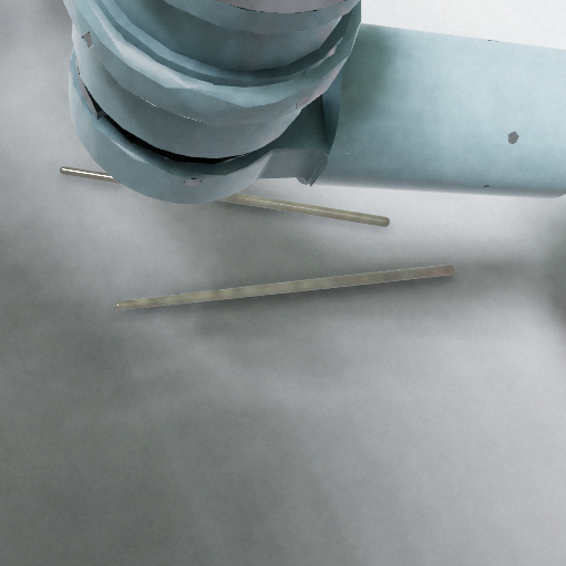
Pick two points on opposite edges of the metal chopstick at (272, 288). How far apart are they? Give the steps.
True size ≈ 17.9 cm
Edge pixels: (114, 306), (455, 269)
Apparent size = √((455 - 114)² + (306 - 269)²) = 343 px
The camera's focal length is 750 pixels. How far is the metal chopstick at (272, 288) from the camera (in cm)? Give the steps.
Distance = focal length × true size / apparent size = 750 × 17.9 / 343 = 39.1 cm
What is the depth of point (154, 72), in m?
0.156
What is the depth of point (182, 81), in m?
0.157
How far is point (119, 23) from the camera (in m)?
0.154
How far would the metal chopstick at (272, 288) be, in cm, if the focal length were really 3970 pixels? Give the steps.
Distance = focal length × true size / apparent size = 3970 × 17.9 / 343 = 207.2 cm
